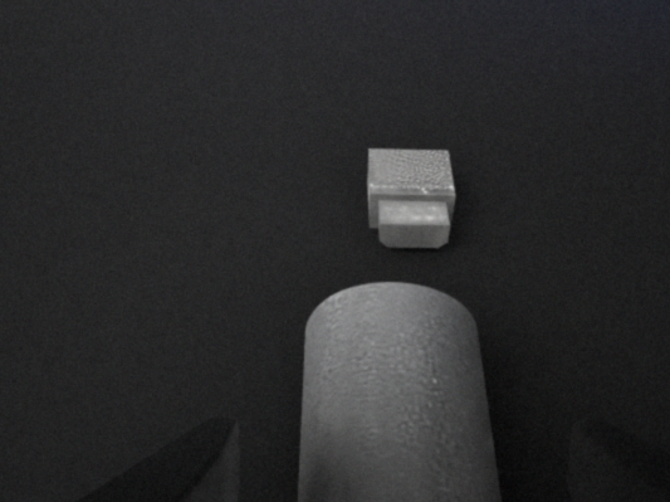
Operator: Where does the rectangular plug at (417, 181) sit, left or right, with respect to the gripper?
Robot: right
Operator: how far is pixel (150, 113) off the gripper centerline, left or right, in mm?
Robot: 67 left
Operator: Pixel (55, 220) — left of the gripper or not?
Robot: yes
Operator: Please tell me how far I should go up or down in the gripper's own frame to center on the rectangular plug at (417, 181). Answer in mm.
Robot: 24 up
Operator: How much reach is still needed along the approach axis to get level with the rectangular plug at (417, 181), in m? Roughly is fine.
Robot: 0.09
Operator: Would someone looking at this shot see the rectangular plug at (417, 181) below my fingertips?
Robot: no
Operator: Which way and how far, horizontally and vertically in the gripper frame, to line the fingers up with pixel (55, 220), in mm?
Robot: 83 left, 13 up
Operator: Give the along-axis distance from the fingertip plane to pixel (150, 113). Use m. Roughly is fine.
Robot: 0.13
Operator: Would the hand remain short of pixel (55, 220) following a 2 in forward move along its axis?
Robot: yes
